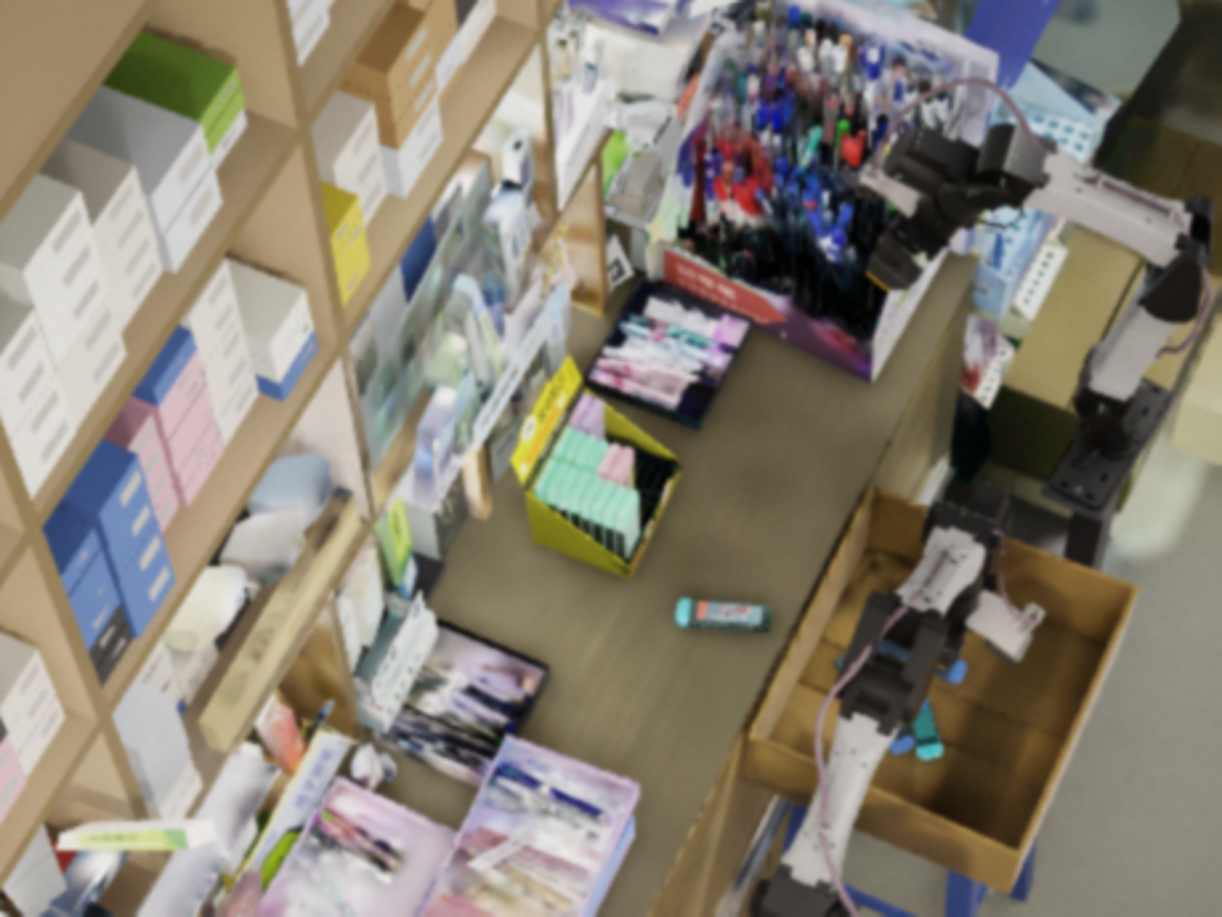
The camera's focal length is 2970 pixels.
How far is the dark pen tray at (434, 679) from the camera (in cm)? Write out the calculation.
True span ≈ 14.5 cm
Edges: (424, 664), (533, 710)
Span in the image = √((533 − 424)² + (710 − 664)²) = 118 px
Depth = focal length × true span / span in the image = 2970 × 14.5 / 118 = 365.0 cm
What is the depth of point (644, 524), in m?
3.649
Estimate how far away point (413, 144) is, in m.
3.029
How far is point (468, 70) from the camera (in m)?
3.153
